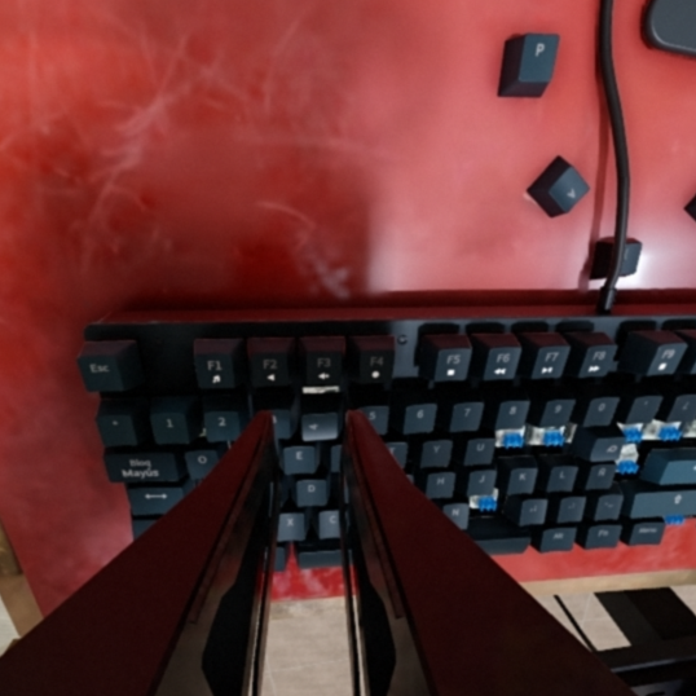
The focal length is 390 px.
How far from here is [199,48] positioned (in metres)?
0.135

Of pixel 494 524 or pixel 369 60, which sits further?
pixel 494 524

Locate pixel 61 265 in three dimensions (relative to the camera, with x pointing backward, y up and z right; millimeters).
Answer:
(-156, 34, -118)

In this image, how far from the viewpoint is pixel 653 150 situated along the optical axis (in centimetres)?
16.9

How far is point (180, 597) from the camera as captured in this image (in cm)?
4.4

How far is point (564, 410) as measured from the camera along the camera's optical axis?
0.166 meters

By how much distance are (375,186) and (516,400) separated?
4.10 inches

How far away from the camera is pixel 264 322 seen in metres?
0.151

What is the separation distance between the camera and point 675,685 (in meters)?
0.292

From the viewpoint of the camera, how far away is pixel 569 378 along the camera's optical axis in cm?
18.1

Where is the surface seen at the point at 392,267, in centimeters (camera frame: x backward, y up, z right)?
(-17.5, 3.6, 1.9)

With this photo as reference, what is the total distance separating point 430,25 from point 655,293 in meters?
0.159

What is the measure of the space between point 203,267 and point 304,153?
2.45 inches

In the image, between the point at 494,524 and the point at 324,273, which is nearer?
the point at 324,273

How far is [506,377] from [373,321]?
0.056 meters

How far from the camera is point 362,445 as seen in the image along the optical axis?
3.26 inches

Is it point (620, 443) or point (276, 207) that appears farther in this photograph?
point (620, 443)
